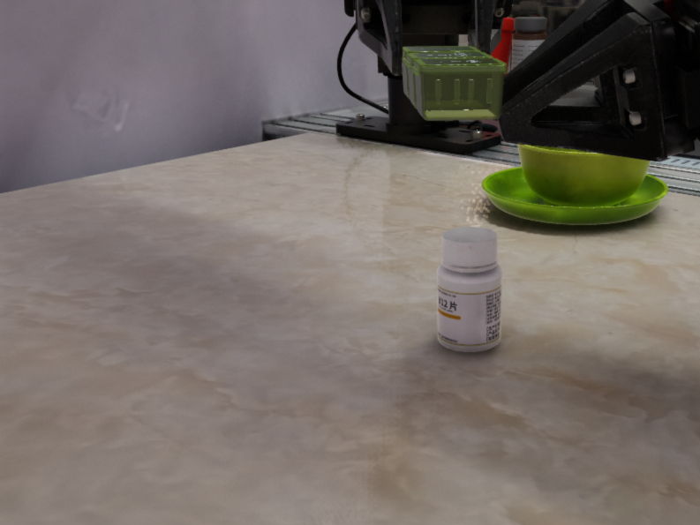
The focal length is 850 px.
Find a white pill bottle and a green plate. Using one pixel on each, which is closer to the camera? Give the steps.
White pill bottle: at (460, 318), depth: about 43.4 cm
Green plate: at (522, 204), depth: about 64.5 cm
Depths: 43.4 < 64.5
Closer to the camera: white pill bottle
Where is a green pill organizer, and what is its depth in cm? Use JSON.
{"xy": [438, 80], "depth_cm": 38.1}
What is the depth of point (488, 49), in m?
0.440
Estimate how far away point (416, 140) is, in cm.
93.5
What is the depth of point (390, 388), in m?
0.405
